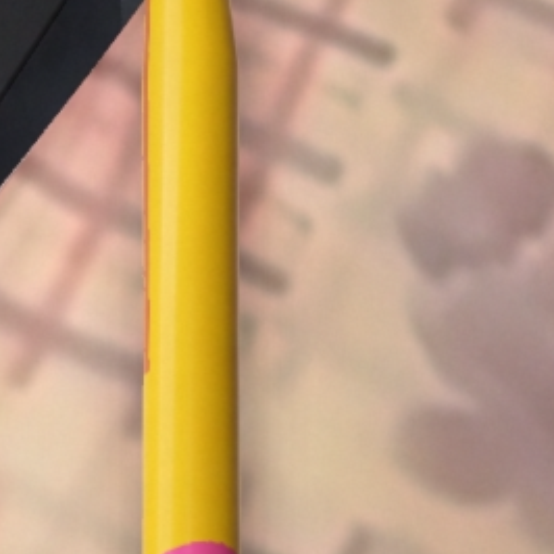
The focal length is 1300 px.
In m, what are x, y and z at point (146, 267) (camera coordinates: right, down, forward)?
(-0.013, -0.001, 0.125)

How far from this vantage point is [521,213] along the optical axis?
0.456ft

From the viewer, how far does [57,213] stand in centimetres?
13.4

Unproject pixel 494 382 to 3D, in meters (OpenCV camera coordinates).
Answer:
(0.022, 0.011, 0.133)

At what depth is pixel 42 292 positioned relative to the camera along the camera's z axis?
13.2cm

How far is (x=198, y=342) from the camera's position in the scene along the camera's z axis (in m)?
0.120

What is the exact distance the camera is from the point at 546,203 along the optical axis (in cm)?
13.9

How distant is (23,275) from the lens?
0.433ft

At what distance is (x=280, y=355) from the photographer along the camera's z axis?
5.20 inches

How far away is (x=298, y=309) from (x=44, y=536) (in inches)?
1.36

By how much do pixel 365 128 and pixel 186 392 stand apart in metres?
0.038

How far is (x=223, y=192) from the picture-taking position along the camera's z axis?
0.125 metres

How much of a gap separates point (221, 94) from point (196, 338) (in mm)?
24

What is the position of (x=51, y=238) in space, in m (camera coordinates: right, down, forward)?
(-0.023, -0.004, 0.133)

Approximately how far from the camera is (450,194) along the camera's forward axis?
13.9 cm
